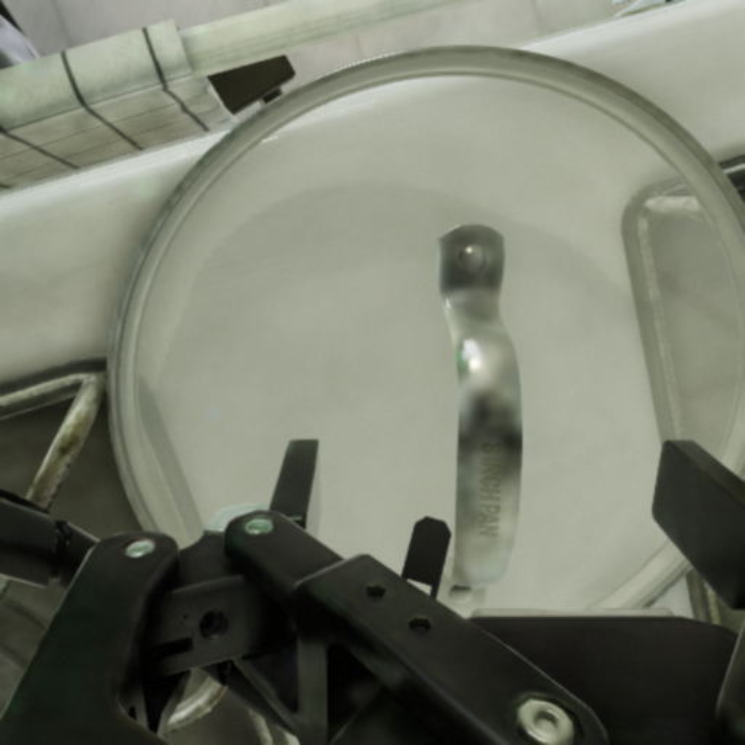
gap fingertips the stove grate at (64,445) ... 109 mm.
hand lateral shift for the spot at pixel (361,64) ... Left: 28 mm.
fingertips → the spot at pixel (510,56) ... 105 mm.
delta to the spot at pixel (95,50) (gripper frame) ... Left: 147 mm; up: 124 mm; forward: 182 mm.
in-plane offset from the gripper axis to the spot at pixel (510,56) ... Right: 11 mm; up: 100 mm.
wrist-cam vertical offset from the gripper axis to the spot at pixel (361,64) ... Up: 97 mm.
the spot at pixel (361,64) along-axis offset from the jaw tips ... 30 mm.
